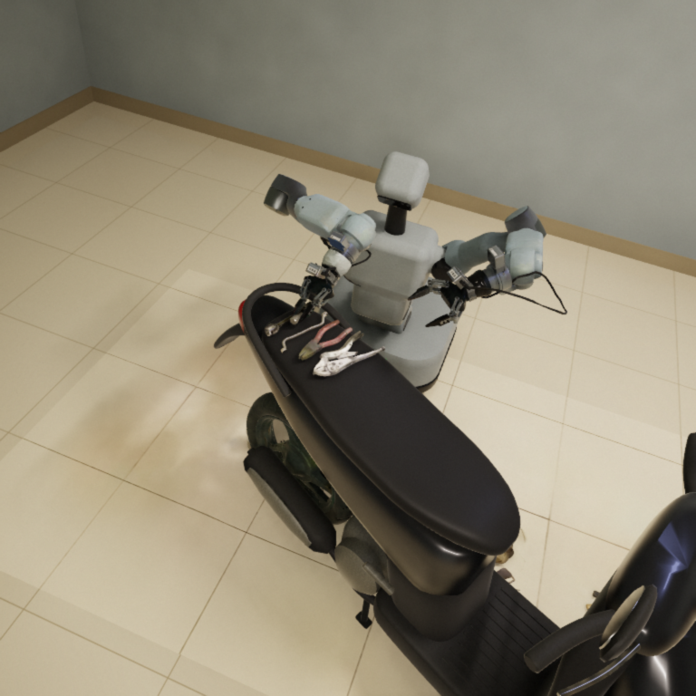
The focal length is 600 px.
Between the red-handled pliers at x=310, y=347 and the spot at x=349, y=319, the one that comes first in depth is the red-handled pliers at x=310, y=347.
Of the spot at x=116, y=624 and the silver locking pliers at x=344, y=362, the more distant from the viewpoint is the spot at x=116, y=624.
The camera sees the black motorcycle at x=449, y=548 at a depth of 1.38 m.
